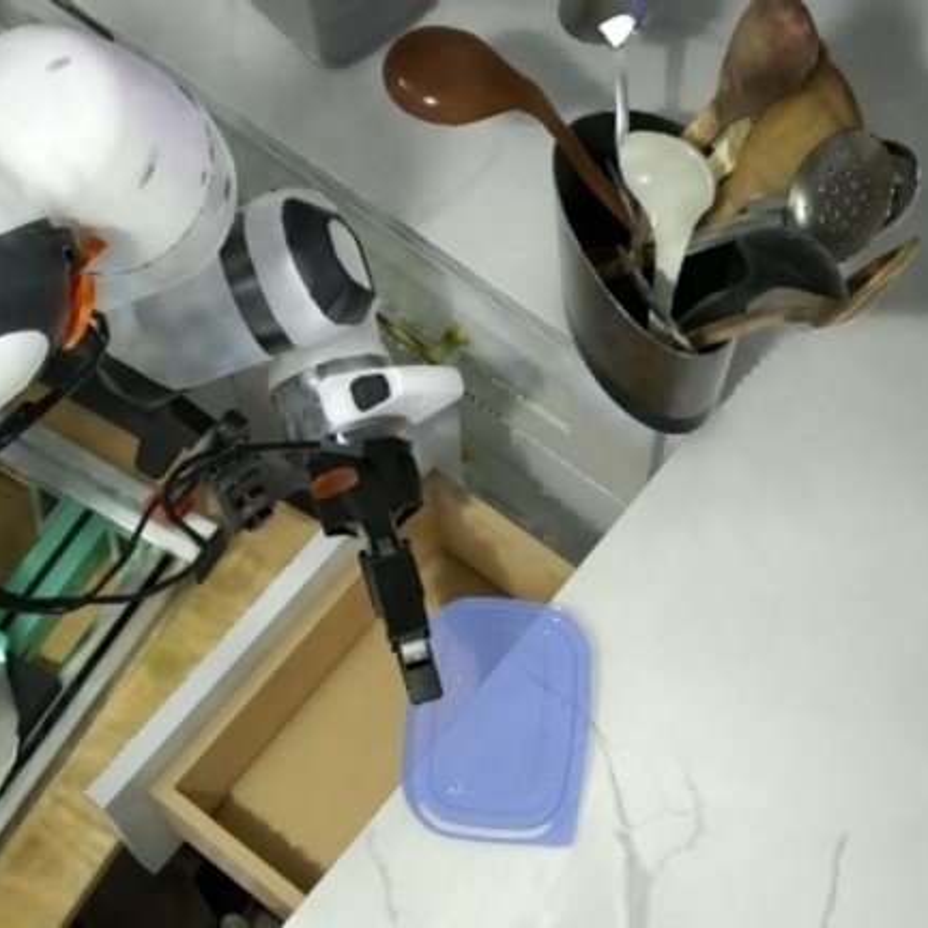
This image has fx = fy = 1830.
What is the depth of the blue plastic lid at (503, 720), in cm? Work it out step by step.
Physical size ≈ 12.0 cm
Opposite edges: (406, 711), (588, 729)
Size in the image = √((588 - 406)² + (729 - 711)²) = 183 px
Distance from the camera = focal length · physical size / size in the image = 1830 · 12.0 / 183 = 120.0 cm
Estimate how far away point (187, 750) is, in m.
1.30
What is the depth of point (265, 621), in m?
1.29
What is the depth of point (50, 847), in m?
1.38
